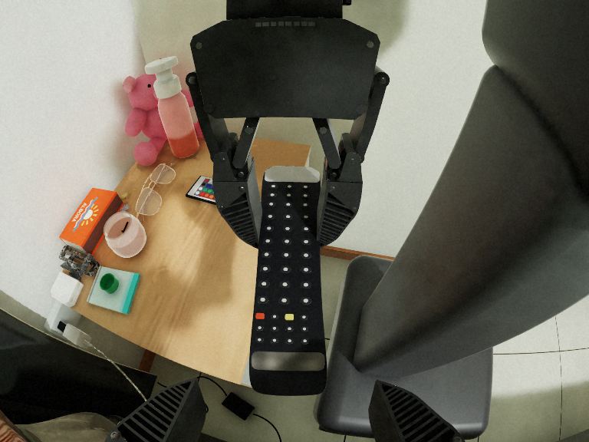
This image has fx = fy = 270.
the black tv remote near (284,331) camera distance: 15.5 cm
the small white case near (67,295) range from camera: 32.8 cm
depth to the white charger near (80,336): 36.0 cm
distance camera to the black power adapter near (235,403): 65.8 cm
